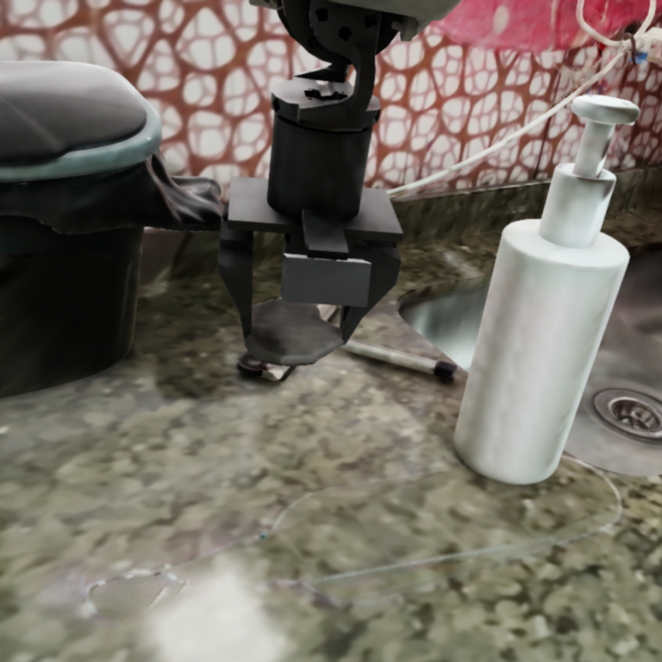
the white soap pump bottle at [544, 313] further than 800mm from cam
Write 1 for yes and 0 for no.
0

the steel sink squeegee at [371, 349] further than 1000mm from cam
Write 1 for yes and 0 for no.
0

the surface at [134, 242] further than 800mm from cam
Write 1 for yes and 0 for no.
0

